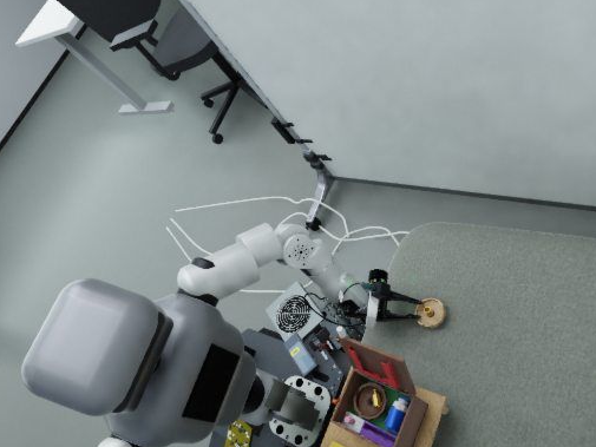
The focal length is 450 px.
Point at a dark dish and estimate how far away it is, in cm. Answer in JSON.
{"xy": [365, 409], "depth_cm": 86.2}
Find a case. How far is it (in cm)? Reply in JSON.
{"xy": [369, 361], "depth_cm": 79.6}
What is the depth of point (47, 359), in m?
0.599
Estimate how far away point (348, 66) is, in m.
1.153
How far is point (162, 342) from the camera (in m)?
0.682
